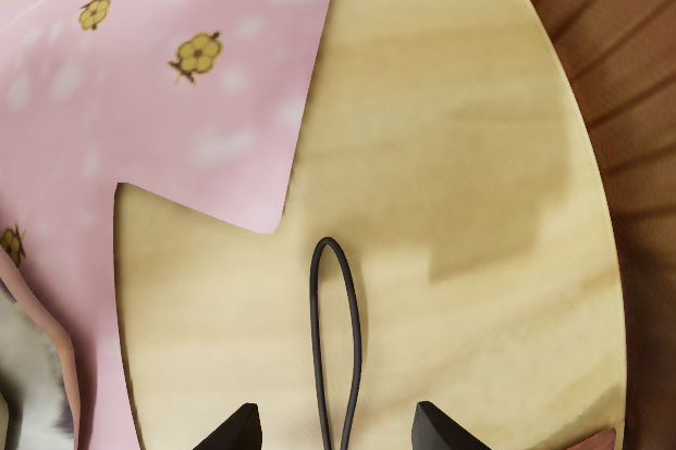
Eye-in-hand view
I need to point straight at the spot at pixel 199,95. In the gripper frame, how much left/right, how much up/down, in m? left: 0.051; up: 0.083
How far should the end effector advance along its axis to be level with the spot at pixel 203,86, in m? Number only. 0.067
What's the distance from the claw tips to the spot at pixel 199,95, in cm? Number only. 11.8
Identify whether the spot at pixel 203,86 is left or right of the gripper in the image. left
